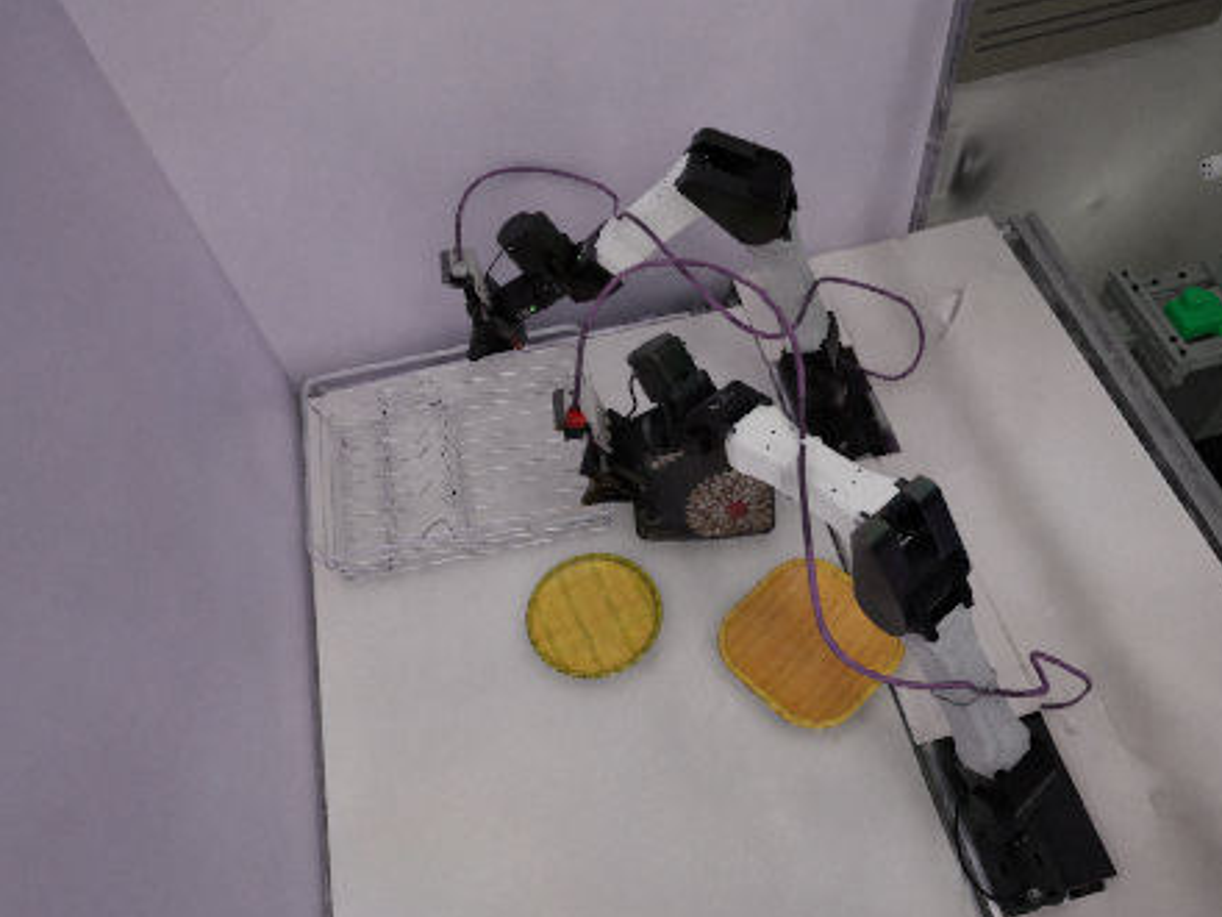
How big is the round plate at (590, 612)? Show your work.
Actual size: about 18.2 cm
Edge pixels: (524, 615), (663, 615)
Size in the image = 663 - 524 = 139 px
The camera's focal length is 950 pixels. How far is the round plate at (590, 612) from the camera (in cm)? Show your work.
Depth = focal length * actual size / size in the image = 950 * 18.2 / 139 = 124.4 cm
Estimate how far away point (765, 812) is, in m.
1.122
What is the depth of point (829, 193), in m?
1.462
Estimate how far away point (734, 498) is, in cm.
133.6
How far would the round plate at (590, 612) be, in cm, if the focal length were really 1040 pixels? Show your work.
Depth = focal length * actual size / size in the image = 1040 * 18.2 / 139 = 136.2 cm
